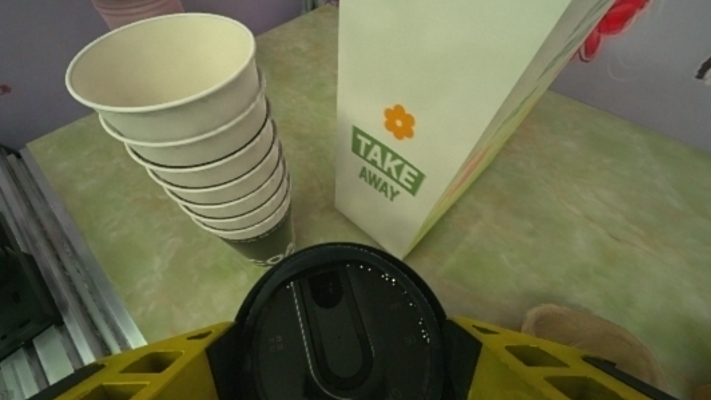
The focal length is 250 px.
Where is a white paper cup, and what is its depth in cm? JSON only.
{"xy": [186, 58], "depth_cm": 16.0}
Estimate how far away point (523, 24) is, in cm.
9.6
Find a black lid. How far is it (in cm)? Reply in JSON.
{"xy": [312, 321], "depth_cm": 9.2}
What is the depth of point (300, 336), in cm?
8.9
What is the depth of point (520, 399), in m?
0.05
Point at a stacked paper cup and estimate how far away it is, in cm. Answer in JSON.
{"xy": [247, 123], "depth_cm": 13.5}
